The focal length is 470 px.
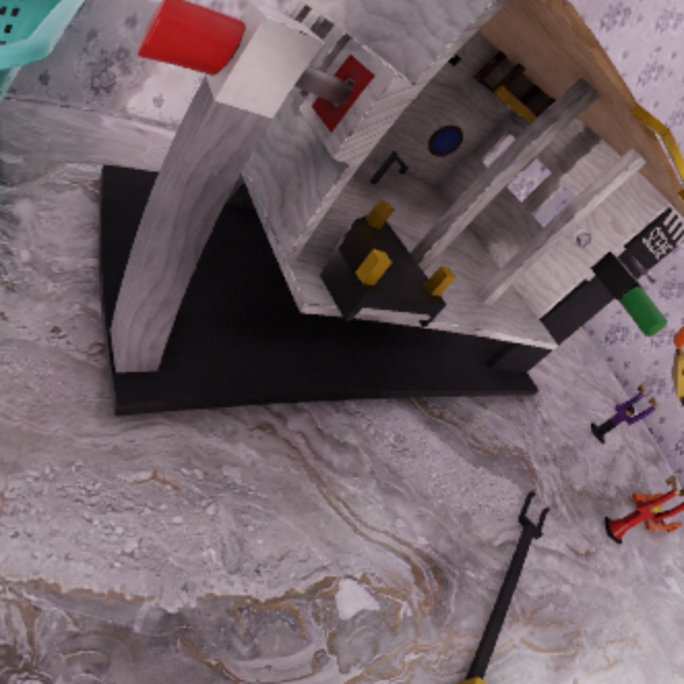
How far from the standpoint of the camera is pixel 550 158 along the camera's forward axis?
0.298m

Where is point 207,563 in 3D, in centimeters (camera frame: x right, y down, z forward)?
(-5.6, 8.0, 16.1)

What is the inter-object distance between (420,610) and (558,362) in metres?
0.409

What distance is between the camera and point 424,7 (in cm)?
13.4

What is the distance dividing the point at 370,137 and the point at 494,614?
8.80 inches

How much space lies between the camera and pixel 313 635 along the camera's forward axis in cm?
15.7

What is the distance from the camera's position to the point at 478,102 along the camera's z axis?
12.37 inches

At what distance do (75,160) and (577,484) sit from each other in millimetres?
478

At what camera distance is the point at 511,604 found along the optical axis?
21.4 centimetres

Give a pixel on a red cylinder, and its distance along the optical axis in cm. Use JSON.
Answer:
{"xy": [178, 44], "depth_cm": 10.9}

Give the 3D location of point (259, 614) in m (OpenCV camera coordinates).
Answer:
(-0.037, 0.099, 0.154)

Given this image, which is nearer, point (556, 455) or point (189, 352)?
point (189, 352)

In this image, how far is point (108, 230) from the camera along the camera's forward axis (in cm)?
25.0

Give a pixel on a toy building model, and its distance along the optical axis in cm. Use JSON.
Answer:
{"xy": [236, 337], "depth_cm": 24.4}

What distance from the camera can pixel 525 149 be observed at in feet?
0.554

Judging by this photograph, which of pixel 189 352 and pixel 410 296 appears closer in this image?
pixel 410 296

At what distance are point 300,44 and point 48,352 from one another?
0.161 meters

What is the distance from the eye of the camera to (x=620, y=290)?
0.251 meters
